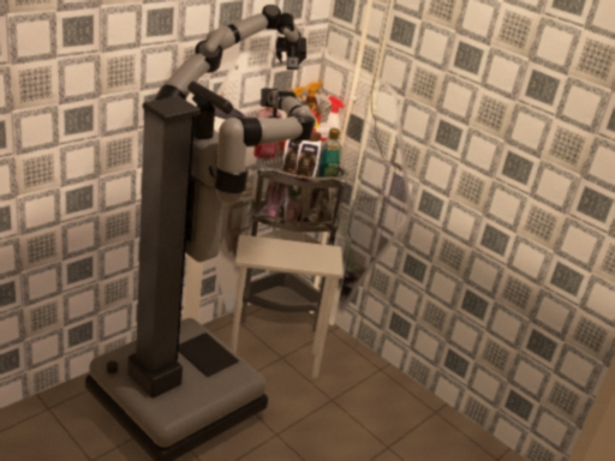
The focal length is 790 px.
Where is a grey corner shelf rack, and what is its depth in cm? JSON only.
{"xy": [310, 226], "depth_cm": 315.7}
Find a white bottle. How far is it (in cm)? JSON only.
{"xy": [310, 155], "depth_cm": 301.9}
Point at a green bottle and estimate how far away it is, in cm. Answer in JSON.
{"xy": [329, 156], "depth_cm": 303.9}
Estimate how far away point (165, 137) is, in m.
2.213
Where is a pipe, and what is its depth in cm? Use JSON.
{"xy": [377, 73], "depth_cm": 291.2}
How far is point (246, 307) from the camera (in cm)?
338.2
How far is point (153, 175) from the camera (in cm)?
230.4
